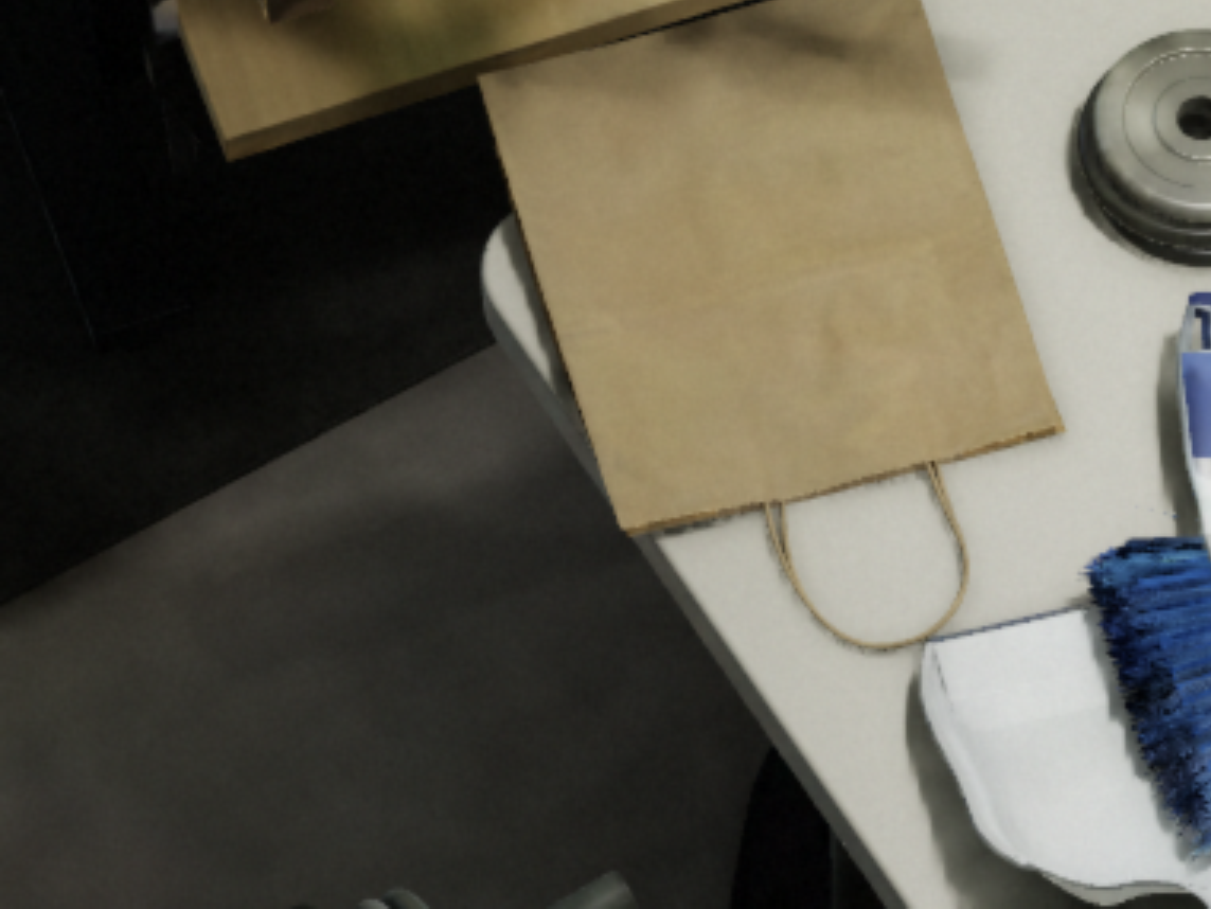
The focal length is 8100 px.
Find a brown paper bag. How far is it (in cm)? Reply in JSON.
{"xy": [815, 201], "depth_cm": 451.0}
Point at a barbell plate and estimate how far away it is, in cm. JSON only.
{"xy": [1177, 71], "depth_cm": 452.2}
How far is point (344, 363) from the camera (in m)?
5.442
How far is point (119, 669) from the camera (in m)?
5.336
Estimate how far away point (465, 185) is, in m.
5.512
